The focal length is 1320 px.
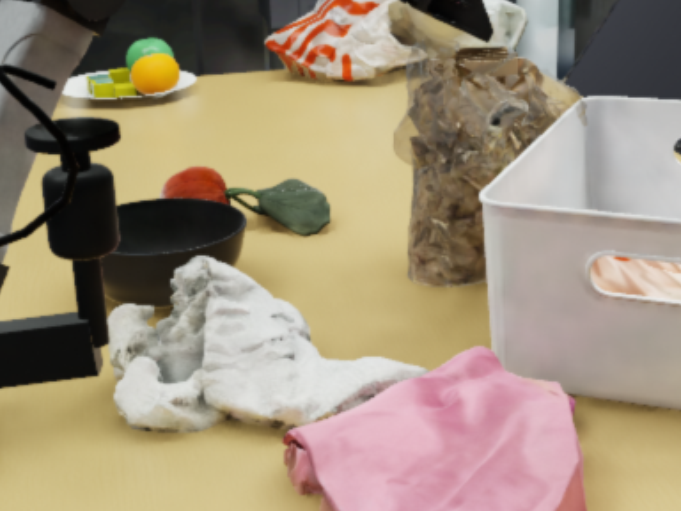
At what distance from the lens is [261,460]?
0.986 m

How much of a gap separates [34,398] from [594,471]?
46.3cm

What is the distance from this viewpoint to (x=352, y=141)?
6.014 ft

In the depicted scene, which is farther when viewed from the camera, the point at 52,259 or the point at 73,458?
the point at 52,259

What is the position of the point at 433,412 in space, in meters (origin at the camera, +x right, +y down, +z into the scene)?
(0.066, 0.111, 0.935)

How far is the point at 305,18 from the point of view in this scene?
7.364ft

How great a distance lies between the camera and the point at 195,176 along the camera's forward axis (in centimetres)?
146.4

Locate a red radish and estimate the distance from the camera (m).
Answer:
(295, 199), 1.492 m

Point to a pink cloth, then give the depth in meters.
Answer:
(426, 483), 0.863 meters

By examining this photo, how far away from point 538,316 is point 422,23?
121.9cm

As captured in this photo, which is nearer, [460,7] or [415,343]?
[415,343]

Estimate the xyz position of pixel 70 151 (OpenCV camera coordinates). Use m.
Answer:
(-0.123, -0.047, 0.607)

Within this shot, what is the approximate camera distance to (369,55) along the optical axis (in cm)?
213.3

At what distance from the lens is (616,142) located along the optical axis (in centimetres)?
135.1

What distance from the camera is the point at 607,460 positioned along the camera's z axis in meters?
0.965

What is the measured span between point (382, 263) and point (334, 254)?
0.059 metres

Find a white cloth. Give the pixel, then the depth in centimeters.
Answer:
[220, 320], 105.8 centimeters

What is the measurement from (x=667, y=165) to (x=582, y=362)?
368 mm

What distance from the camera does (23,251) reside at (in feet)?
4.755

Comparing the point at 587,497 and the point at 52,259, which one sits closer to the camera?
the point at 587,497
